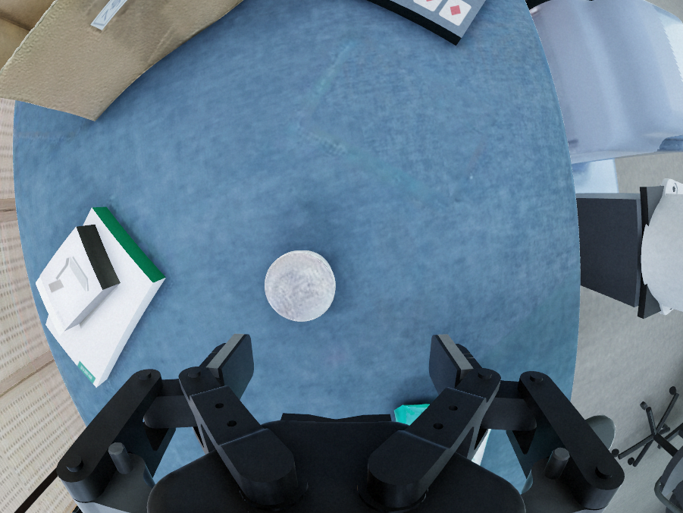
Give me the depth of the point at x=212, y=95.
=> Somewhere near 25.6 cm.
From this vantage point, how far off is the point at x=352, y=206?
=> Estimated at 26.9 cm.
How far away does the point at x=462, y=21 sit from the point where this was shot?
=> Around 22.0 cm.
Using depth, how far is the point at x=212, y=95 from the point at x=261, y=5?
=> Just about 10.8 cm.
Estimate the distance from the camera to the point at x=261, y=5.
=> Around 23.9 cm.
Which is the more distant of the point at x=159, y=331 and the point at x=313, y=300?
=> The point at x=159, y=331, I'd say.
